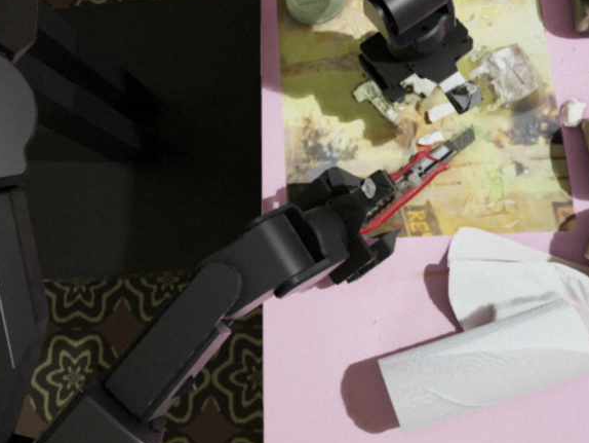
Operator: From this vantage point, how far off is the white paper towel roll located at x=523, y=343?
A. 34.4 cm
B. 63.7 cm
Robot: B
Operator: How much does the white paper towel roll located at x=523, y=343 measure along its longest side?
A. 20.6 cm
B. 33.3 cm
Robot: A
Operator: How far does the grey l-shaped scrap located at x=372, y=91 lie from the point of view of this shot?
A. 79.4 cm
B. 114.4 cm
Robot: A
Operator: In three-dimensional space, how far apart are the white paper towel roll located at x=523, y=343 and the grey l-shaped scrap located at x=372, y=91?
A. 65.0 cm
B. 8.7 cm
C. 17.0 cm
D. 33.3 cm
Robot: D
